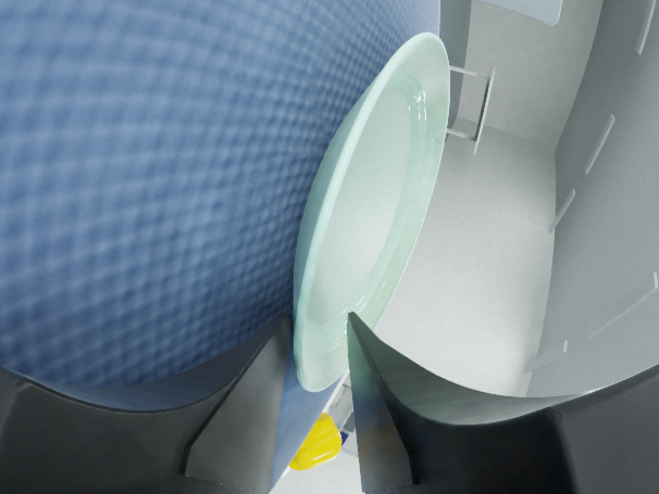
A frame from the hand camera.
Query: Give me the direct distance from the surface at column 338, row 198 to the surface at column 400, row 140. Roughly is fine.
Result: 8 centimeters
Query: Which one is deeper in the image, the green plate at pixel column 357, row 184 or the surface at column 270, row 249?
Result: The green plate at pixel column 357, row 184
Query: I want to know how far the surface at column 338, row 198 is from the camera. Roughly is fine.
Result: 13 centimeters
Query: Depth estimate for the surface at column 261, row 64, please. Roughly is fine.
Result: 7 centimeters
Query: How far is the surface at column 400, row 140 from me, looking through this camera? Roughly is fine.
Result: 18 centimeters
